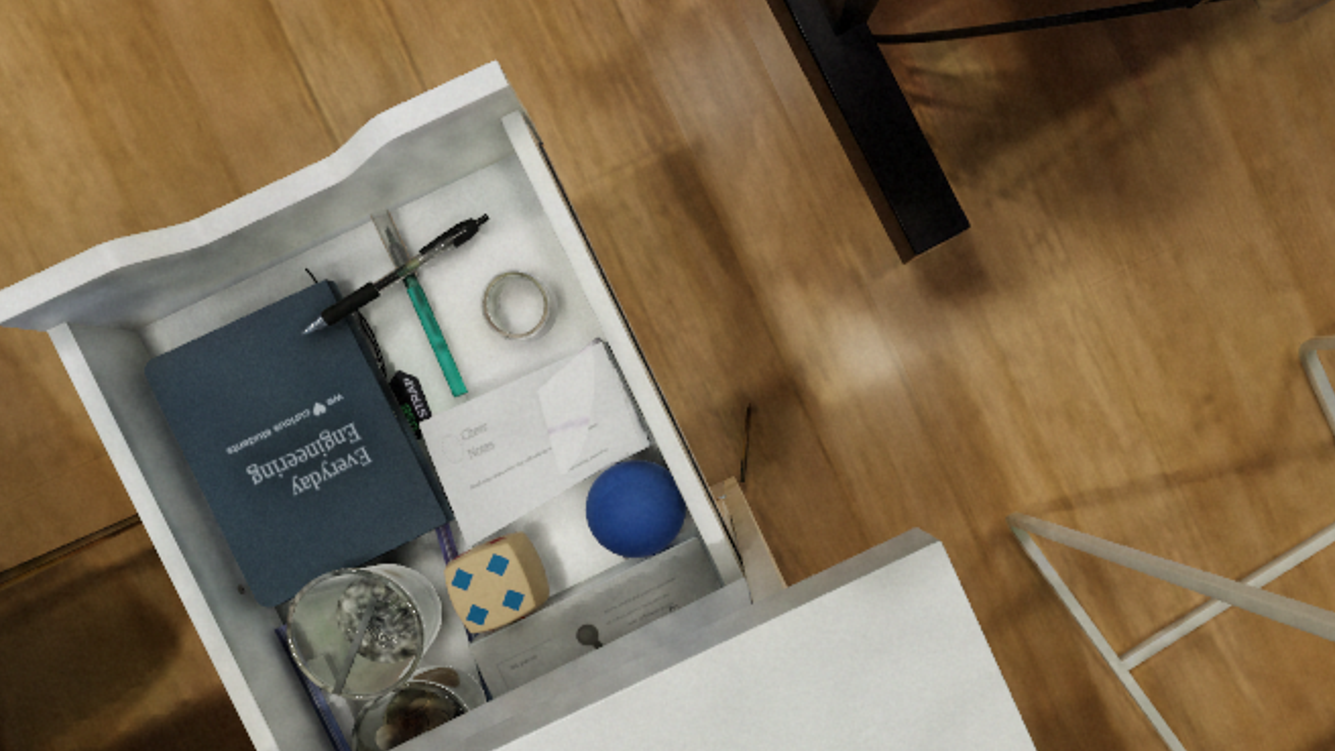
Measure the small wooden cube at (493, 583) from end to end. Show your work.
Actual size ≈ 6.1 cm
Endpoints: (453, 604), (541, 560)
Size in pixels = √((541 - 453)² + (604 - 560)²) = 98 px
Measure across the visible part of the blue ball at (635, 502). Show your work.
Actual size ≈ 6.2 cm
Endpoints: (635, 460), (635, 557)
Size in pixels = 557 - 460 = 97 px
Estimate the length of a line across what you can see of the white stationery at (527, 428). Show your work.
Actual size ≈ 8.1 cm
Endpoints: (508, 384), (557, 495)
Size in pixels = √((557 - 508)² + (495 - 384)²) = 121 px
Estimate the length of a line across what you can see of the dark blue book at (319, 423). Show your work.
Actual size ≈ 13.5 cm
Endpoints: (199, 484), (390, 389)
Size in pixels = √((390 - 199)² + (484 - 389)²) = 213 px
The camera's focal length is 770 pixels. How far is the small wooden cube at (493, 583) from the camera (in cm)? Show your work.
Depth = focal length × actual size / size in pixels = 770 × 6.1 / 98 = 47.9 cm
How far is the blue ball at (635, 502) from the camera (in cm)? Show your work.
Depth = focal length × actual size / size in pixels = 770 × 6.2 / 97 = 49.2 cm
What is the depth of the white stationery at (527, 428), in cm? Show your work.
Depth = focal length × actual size / size in pixels = 770 × 8.1 / 121 = 51.5 cm
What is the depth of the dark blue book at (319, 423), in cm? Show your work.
Depth = focal length × actual size / size in pixels = 770 × 13.5 / 213 = 48.8 cm
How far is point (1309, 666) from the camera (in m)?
1.08
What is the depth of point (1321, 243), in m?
1.07
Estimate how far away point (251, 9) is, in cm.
101.3
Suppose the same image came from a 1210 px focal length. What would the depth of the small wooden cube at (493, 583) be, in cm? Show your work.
Depth = focal length × actual size / size in pixels = 1210 × 6.1 / 98 = 75.3 cm
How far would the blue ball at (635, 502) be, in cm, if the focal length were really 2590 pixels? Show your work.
Depth = focal length × actual size / size in pixels = 2590 × 6.2 / 97 = 165.5 cm
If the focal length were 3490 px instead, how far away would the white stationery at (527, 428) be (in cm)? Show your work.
Depth = focal length × actual size / size in pixels = 3490 × 8.1 / 121 = 233.6 cm
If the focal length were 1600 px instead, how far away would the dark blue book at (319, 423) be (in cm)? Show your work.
Depth = focal length × actual size / size in pixels = 1600 × 13.5 / 213 = 101.4 cm
